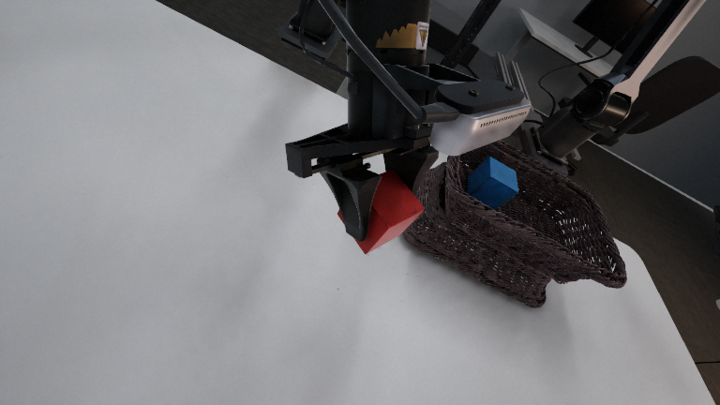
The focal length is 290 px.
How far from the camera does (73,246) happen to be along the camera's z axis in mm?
290

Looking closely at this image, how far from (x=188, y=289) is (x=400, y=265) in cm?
27.5

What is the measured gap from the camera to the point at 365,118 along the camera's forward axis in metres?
0.207

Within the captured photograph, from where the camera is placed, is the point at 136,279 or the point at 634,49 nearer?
the point at 136,279

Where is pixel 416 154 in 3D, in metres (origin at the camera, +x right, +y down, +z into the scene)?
(0.049, -0.042, 0.250)

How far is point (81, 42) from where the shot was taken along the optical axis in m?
0.440

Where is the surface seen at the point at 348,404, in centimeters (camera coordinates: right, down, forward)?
(-1.2, 21.4, 30.4)

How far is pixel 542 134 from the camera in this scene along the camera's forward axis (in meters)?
0.690

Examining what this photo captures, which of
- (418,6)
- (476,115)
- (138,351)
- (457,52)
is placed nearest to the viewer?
(476,115)

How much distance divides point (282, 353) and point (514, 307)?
37.6cm

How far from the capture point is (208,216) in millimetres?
362

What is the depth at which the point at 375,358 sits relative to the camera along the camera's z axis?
0.342 m

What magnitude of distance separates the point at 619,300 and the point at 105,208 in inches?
35.18

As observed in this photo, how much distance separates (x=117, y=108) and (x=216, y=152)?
0.459ft

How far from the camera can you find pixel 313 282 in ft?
1.200

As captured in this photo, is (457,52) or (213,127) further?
(457,52)

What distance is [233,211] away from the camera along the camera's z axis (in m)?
0.379
